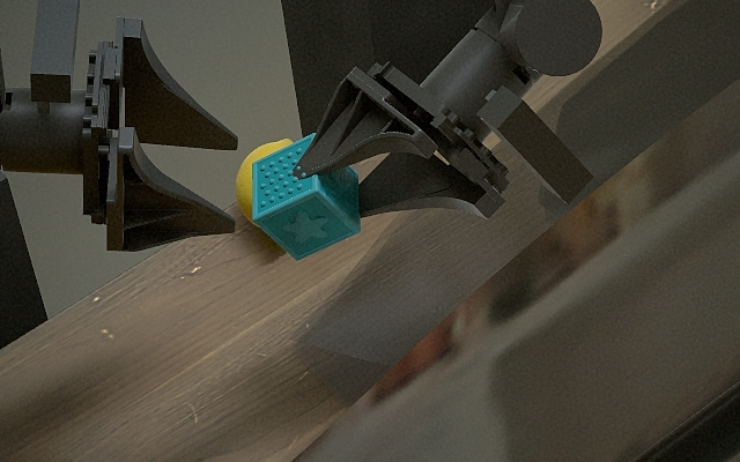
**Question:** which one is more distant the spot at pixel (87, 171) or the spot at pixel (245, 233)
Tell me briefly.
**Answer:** The farther one is the spot at pixel (245, 233).

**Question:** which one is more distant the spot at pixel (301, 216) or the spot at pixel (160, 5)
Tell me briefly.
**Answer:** The farther one is the spot at pixel (160, 5).

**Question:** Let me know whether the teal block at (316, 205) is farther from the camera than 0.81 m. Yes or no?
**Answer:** yes

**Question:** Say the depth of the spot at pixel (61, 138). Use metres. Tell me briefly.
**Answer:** Looks like 1.66 m.

